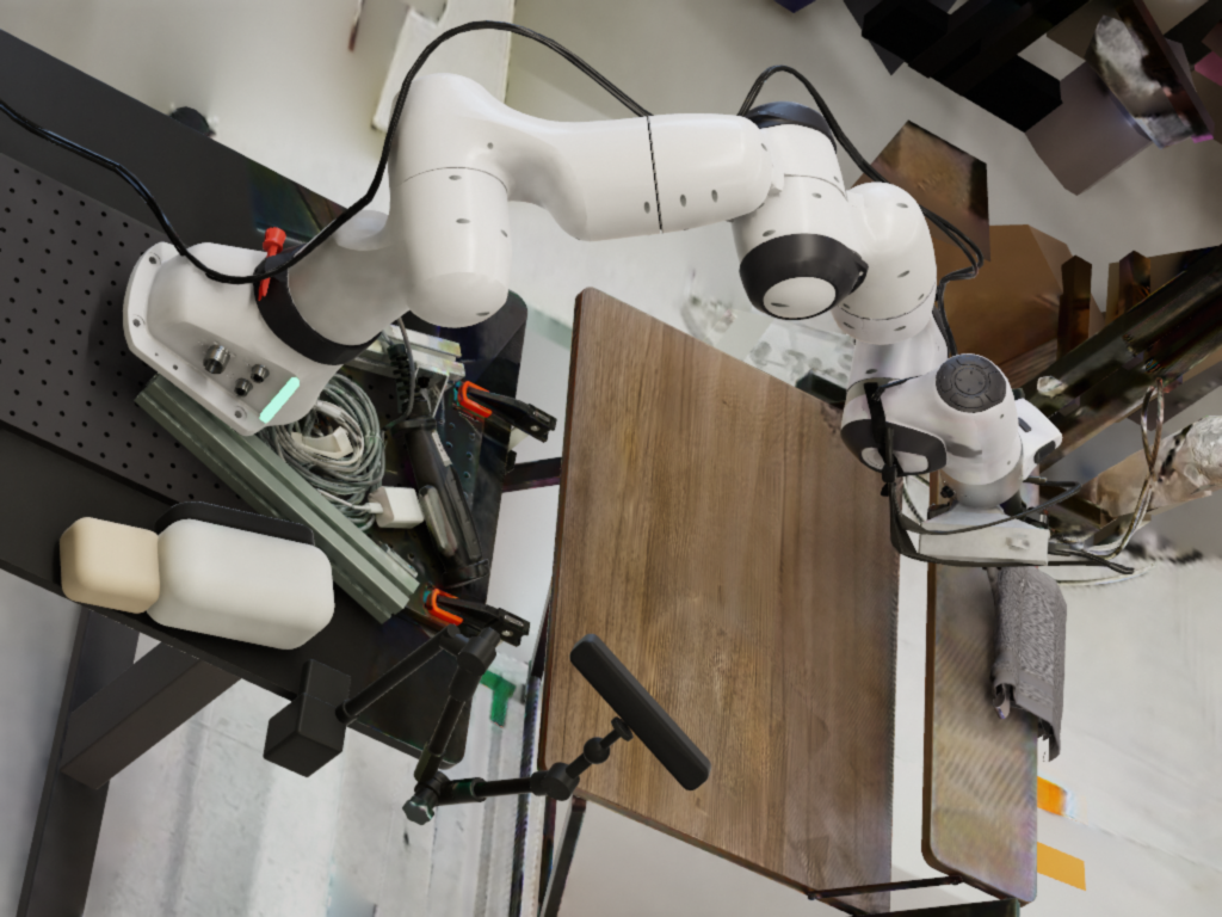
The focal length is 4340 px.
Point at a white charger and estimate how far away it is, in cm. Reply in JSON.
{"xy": [394, 498], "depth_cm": 435.2}
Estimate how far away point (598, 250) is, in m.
5.844
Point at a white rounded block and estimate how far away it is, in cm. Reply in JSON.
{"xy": [264, 588], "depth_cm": 414.0}
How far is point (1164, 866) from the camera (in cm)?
596.5
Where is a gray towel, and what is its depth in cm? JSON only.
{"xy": [1029, 644], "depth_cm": 466.1}
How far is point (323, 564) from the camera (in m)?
4.198
